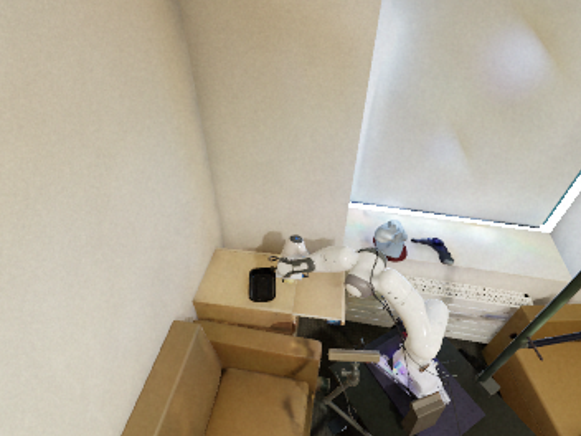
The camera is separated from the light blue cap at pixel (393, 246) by two hundred eight centimetres.
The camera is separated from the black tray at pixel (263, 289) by one hundred ninety-eight centimetres.
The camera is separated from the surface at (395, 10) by one hundred fifty-six centimetres.
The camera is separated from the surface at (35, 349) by ninety centimetres.
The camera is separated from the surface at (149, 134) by one hundred twenty-seven centimetres.
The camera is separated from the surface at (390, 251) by two hundred seven centimetres.
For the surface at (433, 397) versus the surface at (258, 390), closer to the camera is the surface at (433, 397).
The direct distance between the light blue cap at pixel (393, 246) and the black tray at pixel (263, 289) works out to eighty-one centimetres.
